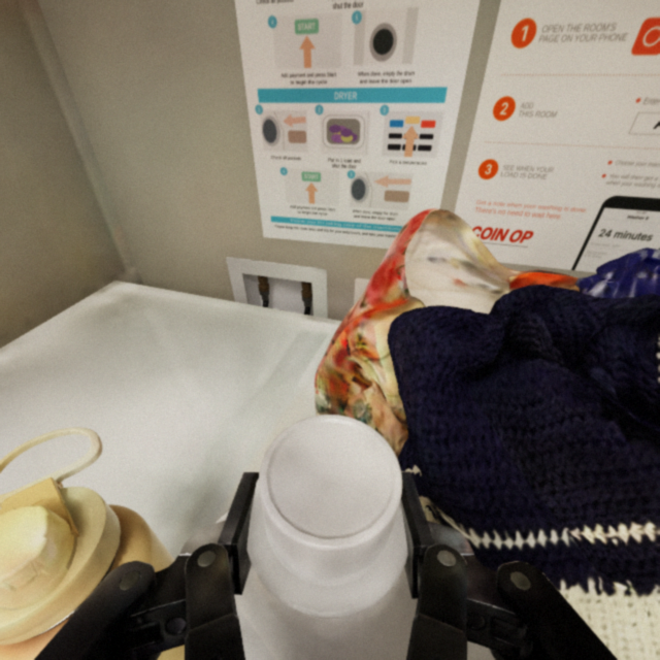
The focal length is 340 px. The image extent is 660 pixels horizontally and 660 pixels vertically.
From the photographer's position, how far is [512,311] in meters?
0.275

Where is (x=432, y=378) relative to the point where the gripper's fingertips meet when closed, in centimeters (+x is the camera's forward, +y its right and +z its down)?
(12.0, 8.2, -2.9)

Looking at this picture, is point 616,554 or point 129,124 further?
point 129,124

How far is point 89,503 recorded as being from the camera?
19.8cm

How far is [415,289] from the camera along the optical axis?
564 mm

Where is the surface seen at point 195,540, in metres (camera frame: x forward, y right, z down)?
(0.112, -0.044, 0.069)

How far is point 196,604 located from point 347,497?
47mm

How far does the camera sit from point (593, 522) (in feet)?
0.753

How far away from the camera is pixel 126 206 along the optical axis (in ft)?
2.921

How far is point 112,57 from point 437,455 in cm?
92.9

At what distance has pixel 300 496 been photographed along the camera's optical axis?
104mm

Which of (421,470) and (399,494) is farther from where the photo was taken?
(421,470)

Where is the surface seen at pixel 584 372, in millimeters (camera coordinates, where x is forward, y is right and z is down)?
(278, 207, 35)

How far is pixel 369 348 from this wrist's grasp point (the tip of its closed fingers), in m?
0.199

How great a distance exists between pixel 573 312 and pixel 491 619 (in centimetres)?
25.7

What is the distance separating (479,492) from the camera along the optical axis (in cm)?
24.8

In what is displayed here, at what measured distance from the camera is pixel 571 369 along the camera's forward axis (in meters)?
0.286

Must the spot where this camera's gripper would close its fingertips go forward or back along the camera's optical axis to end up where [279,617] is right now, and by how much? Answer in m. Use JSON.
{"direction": "back", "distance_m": 0.030}

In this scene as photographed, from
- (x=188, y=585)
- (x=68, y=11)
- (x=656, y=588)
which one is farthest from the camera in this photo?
(x=68, y=11)

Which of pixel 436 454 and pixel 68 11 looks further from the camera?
pixel 68 11

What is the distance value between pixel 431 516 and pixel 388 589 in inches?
8.60

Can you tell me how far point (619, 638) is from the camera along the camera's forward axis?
21.0cm

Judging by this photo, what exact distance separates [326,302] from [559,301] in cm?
65.0

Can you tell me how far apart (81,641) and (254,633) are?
80mm

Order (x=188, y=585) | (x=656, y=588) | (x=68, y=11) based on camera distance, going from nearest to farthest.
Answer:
(x=188, y=585)
(x=656, y=588)
(x=68, y=11)

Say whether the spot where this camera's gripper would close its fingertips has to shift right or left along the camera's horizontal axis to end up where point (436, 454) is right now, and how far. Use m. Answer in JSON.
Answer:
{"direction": "right", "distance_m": 0.082}

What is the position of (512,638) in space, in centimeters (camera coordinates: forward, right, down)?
(9.4, 5.0, 8.5)
